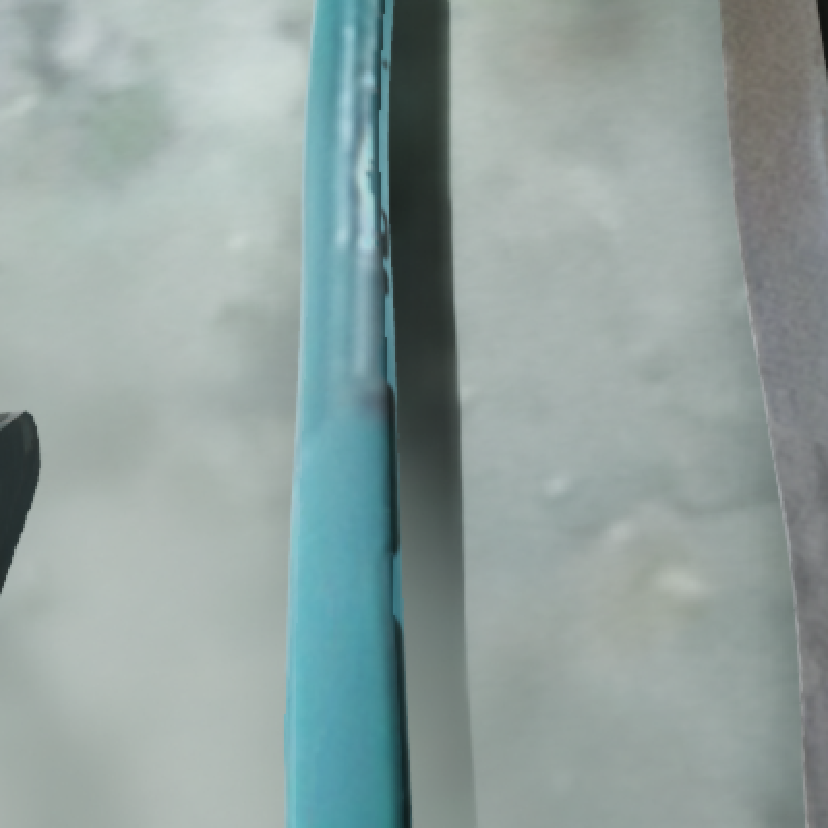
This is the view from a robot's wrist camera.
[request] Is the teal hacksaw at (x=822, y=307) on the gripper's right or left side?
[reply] right
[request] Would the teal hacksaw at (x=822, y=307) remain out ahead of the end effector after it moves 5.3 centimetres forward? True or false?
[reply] True
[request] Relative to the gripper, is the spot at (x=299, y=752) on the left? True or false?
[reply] True
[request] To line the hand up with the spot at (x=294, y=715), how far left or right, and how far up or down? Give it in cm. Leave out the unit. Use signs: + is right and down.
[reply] (-2.2, +8.5)
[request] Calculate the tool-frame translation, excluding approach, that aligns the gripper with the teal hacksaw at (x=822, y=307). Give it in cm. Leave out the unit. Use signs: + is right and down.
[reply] (+7.8, +3.0)
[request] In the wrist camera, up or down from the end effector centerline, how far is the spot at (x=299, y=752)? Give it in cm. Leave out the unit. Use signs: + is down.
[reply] +8.9
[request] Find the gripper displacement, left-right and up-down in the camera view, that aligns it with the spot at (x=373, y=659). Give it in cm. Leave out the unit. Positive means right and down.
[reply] (-0.8, +7.5)
